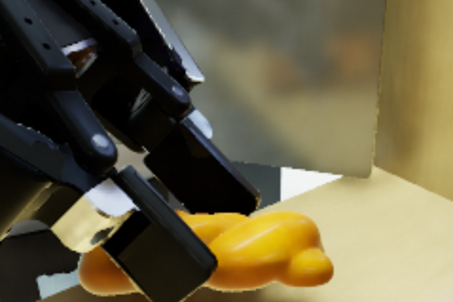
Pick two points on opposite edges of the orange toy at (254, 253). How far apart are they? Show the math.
Physical size ~ 2.0 cm
Endpoints: (254, 217), (254, 288)
Size in pixels = 288 - 217 = 71 px
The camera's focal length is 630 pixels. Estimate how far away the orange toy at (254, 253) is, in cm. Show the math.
Distance from the camera = focal length * physical size / size in pixels = 630 * 2.0 / 71 = 17.7 cm
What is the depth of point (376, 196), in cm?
27.3
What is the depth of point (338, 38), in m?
0.265
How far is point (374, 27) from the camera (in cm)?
26.0
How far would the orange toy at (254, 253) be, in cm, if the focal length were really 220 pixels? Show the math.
Distance from the camera = focal length * physical size / size in pixels = 220 * 2.0 / 71 = 6.2 cm
